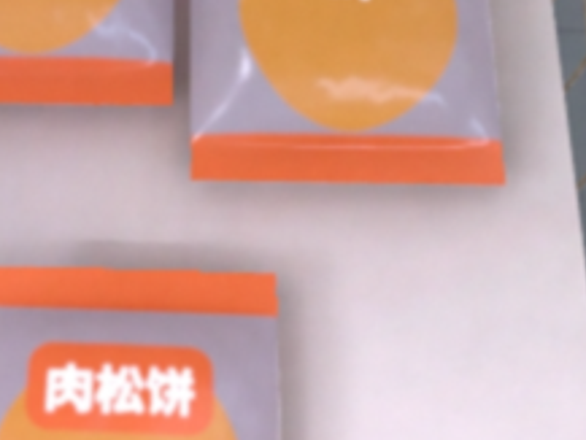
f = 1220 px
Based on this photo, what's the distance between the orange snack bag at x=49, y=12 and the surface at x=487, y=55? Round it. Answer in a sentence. A straight line from the orange snack bag at x=49, y=12 to the surface at x=487, y=55 would be 17 centimeters long.
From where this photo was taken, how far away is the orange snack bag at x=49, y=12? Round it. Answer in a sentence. The image puts the orange snack bag at x=49, y=12 at a depth of 46 centimeters.
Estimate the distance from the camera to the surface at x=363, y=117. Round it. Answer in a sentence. The camera's distance to the surface at x=363, y=117 comes out to 46 centimeters.
